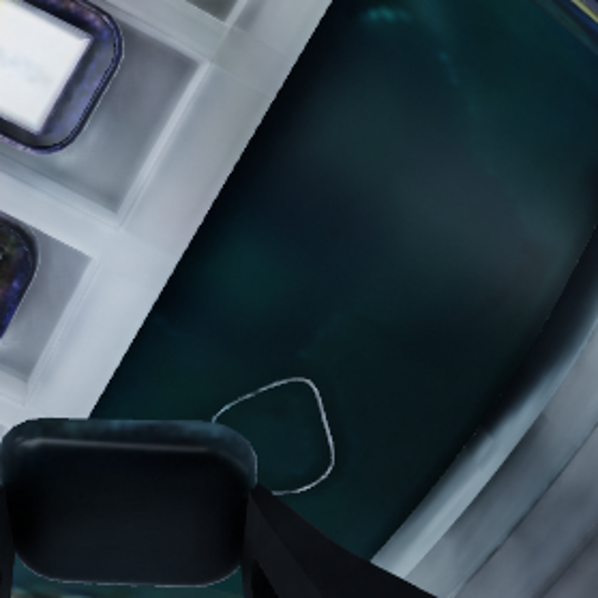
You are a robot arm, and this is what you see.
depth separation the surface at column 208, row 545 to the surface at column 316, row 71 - 6 cm
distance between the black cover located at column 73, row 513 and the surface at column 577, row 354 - 16 cm
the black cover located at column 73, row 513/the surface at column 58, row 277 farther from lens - the surface at column 58, row 277
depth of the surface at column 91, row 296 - 15 cm
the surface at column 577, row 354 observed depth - 20 cm
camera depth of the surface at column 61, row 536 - 10 cm
